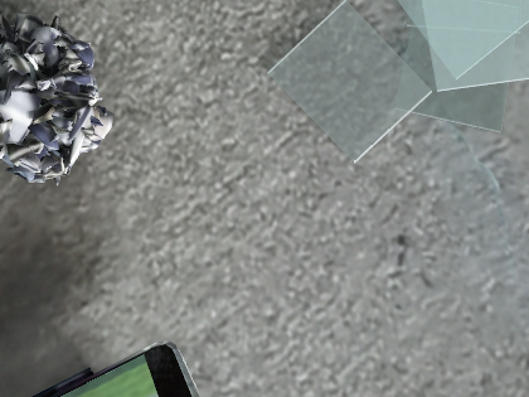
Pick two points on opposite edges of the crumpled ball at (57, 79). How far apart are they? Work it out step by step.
True span ≈ 8.7 cm
Edges: (57, 16), (57, 184)
Span in pixels = 184 − 16 = 168 px
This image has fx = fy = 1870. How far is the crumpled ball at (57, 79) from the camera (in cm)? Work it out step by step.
Distance = focal length × true span ÷ span in pixels = 1870 × 8.7 ÷ 168 = 96.8 cm
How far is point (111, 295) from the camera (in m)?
0.98
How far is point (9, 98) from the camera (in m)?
0.94
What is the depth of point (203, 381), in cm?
97.3
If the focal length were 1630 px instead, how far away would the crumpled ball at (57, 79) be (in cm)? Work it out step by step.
Distance = focal length × true span ÷ span in pixels = 1630 × 8.7 ÷ 168 = 84.4 cm
